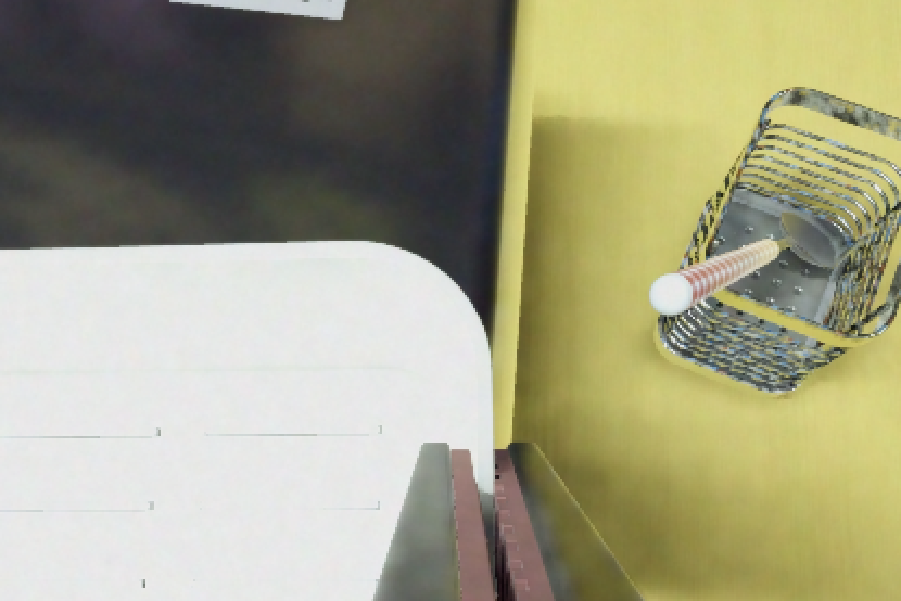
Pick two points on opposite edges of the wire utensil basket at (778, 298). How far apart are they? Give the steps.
True span ~ 13.2 cm
Opposite edges: (746, 392), (862, 106)
Apparent span = sqrt((862 - 746)**2 + (392 - 106)**2) = 309 px
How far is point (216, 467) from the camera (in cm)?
14.2
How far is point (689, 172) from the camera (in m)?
0.420
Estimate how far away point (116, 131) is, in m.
0.207
